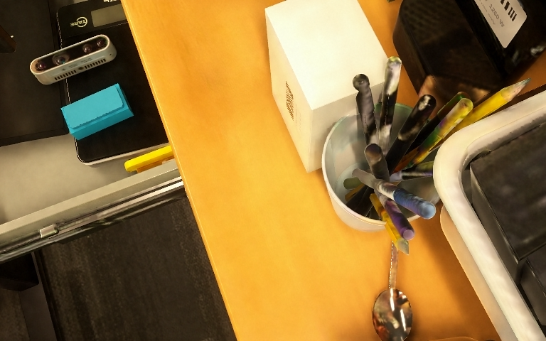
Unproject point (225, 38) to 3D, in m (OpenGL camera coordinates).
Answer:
(-0.041, 0.112, -0.472)

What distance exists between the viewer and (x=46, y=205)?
0.594 metres

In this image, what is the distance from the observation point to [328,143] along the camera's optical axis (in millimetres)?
343

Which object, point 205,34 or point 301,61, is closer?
point 301,61

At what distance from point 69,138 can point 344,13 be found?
39.4 cm

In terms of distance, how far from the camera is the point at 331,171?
0.387 meters

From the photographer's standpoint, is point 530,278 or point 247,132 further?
point 247,132

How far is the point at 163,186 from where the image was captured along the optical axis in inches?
21.72

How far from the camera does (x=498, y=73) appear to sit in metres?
0.404

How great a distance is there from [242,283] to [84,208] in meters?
0.219

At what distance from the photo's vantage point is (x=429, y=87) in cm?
41.7

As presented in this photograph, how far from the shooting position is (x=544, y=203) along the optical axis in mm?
268

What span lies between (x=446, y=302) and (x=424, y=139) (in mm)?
135

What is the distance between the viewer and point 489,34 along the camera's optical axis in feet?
1.296

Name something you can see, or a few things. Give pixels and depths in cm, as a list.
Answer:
- yellow pencil [488,108]: 28.5 cm
- violet pen [399,216]: 31.1 cm
- blue pen [399,197]: 30.7 cm
- metal utensil [388,302]: 40.2 cm
- blue block [115,101]: 57.1 cm

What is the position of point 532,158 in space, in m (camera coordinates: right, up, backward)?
(0.128, 0.006, -0.273)

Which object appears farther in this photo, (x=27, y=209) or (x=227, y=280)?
(x=27, y=209)

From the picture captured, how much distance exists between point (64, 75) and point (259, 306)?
1.156ft
